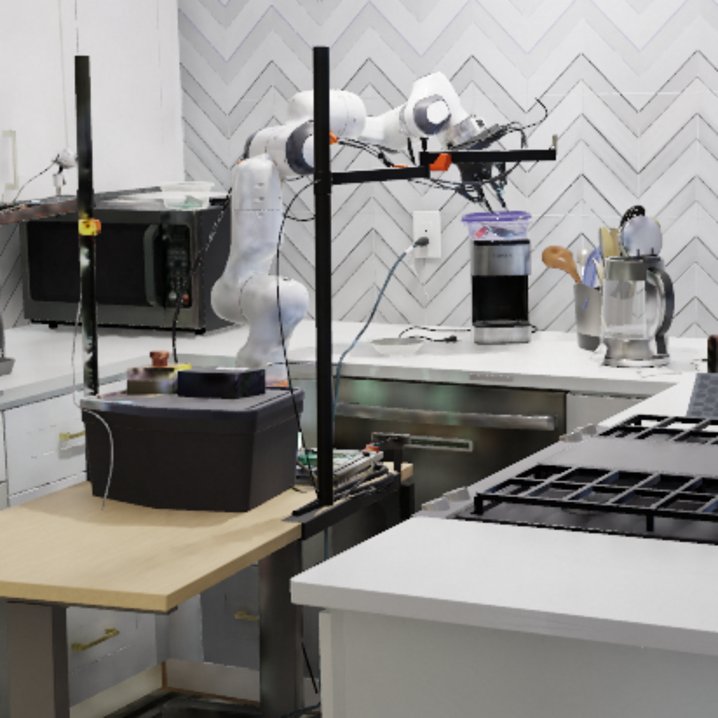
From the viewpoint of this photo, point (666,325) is 397 centimetres away.
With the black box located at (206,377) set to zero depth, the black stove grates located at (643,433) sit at -50 centimetres.
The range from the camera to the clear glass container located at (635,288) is 400 centimetres.
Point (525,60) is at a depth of 457 centimetres.
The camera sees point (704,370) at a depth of 397 centimetres.
